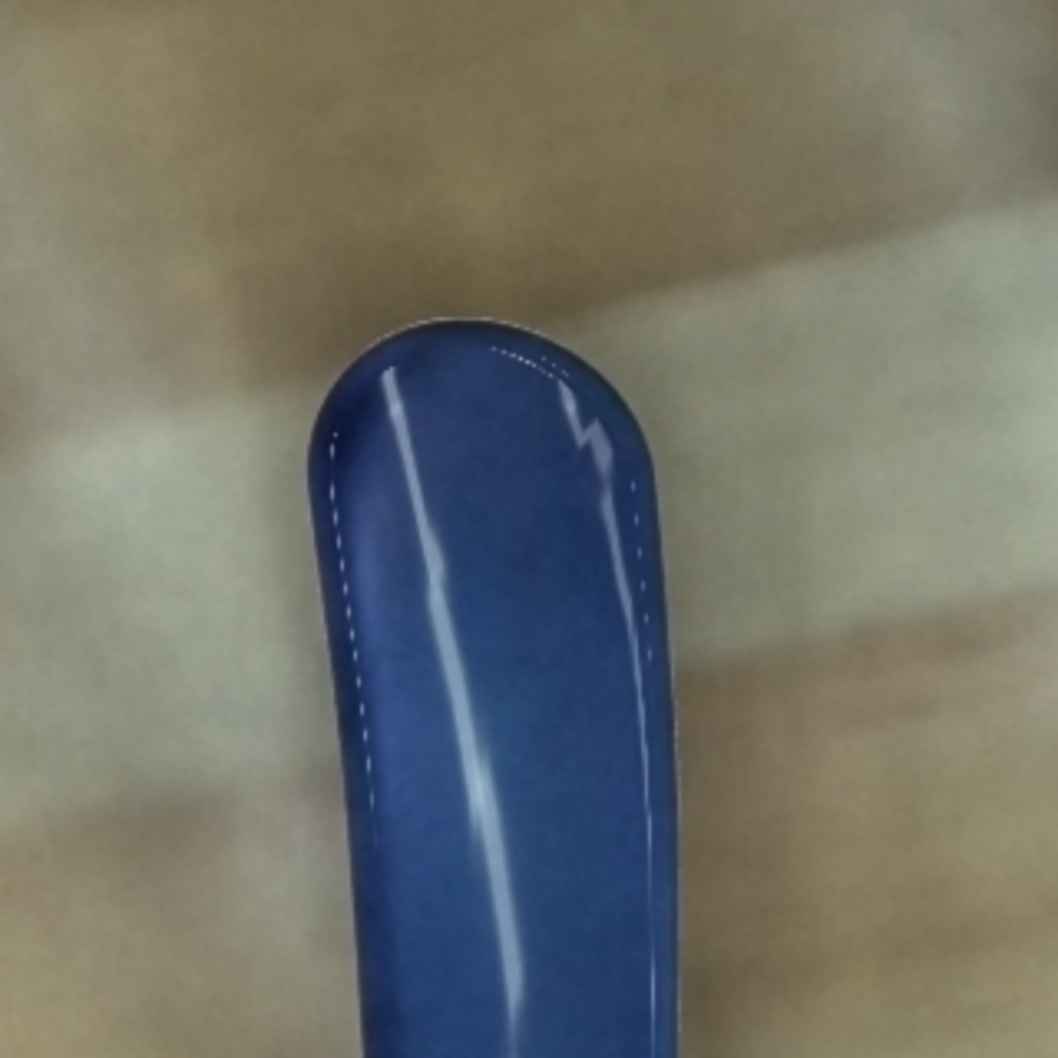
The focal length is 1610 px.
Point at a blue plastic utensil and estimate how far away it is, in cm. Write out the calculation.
Location: (464, 490)
Edges: (361, 1048), (680, 1020)
Size in the image = √((680 − 361)² + (1048 − 1020)²) = 320 px
Physical size ≈ 1.7 cm
Distance from the camera = focal length × physical size / size in the image = 1610 × 1.7 / 320 = 8.6 cm
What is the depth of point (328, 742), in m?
0.116
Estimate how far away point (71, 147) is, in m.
0.110
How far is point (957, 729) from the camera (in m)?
0.116
